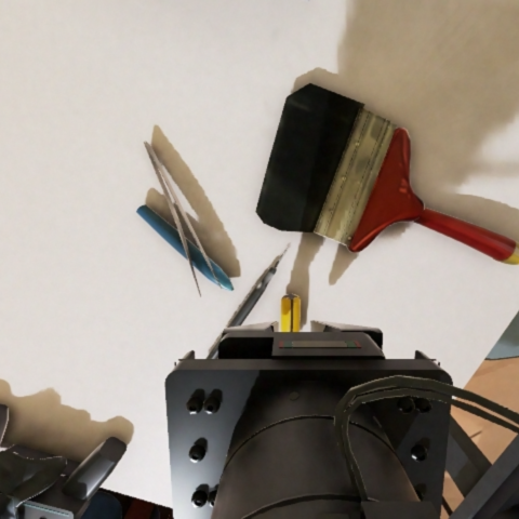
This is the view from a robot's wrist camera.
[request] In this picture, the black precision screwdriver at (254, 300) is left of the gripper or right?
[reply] Left.
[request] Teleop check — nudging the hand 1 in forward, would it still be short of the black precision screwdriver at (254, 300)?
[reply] No.
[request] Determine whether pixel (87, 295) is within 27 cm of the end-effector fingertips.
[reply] Yes.
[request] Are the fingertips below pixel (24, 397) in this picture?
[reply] No.
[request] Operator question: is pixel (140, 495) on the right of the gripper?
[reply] No.
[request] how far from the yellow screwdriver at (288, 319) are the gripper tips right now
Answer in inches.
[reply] 0.4 in.
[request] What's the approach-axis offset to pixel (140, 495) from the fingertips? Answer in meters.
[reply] 0.051 m.
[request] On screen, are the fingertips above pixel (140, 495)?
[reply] Yes.
